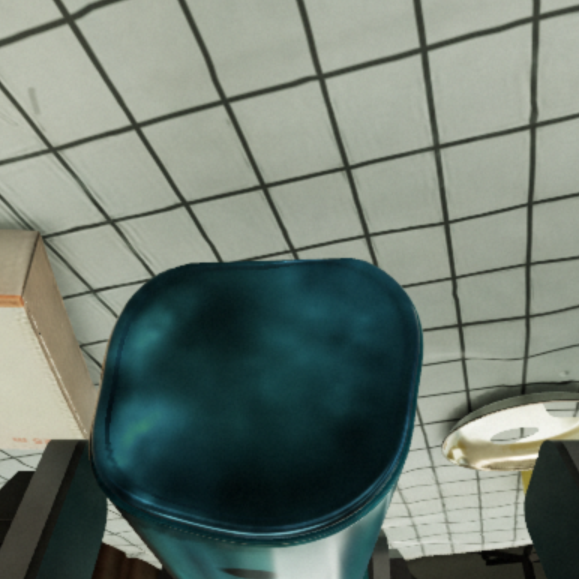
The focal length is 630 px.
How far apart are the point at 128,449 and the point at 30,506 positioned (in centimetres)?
2.0

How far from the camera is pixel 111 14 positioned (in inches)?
8.57

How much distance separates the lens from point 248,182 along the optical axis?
0.911ft

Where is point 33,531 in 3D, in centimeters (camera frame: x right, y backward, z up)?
(-3.7, -8.9, -3.5)

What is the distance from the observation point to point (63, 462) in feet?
0.332

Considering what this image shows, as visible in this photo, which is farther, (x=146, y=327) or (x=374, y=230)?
(x=374, y=230)

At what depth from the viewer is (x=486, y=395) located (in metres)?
0.450

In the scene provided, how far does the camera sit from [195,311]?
10.3 cm

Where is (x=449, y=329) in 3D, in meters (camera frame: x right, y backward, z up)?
(0.095, -0.373, -0.024)

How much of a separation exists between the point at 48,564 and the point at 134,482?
0.059ft

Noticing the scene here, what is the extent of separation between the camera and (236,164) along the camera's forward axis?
26.9 centimetres

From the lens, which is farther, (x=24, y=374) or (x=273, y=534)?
(x=24, y=374)

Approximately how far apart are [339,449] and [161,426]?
2.6 centimetres

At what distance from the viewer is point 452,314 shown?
0.364 meters

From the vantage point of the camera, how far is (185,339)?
0.100 m

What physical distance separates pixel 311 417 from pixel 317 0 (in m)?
0.170

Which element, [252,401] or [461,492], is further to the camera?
[461,492]
